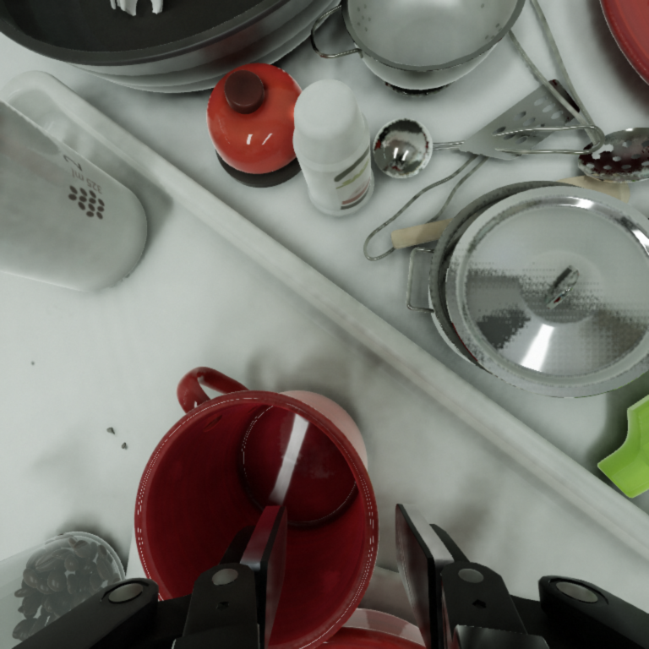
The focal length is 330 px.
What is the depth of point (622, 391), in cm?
18.1
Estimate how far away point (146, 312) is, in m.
0.226
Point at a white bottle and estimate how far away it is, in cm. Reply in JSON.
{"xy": [319, 125], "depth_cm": 15.0}
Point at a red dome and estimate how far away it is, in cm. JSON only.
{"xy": [252, 139], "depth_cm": 19.6}
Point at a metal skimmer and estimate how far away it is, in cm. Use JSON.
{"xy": [615, 139], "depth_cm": 19.6}
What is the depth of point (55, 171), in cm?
16.5
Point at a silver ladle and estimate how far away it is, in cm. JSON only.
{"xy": [391, 154], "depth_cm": 19.8}
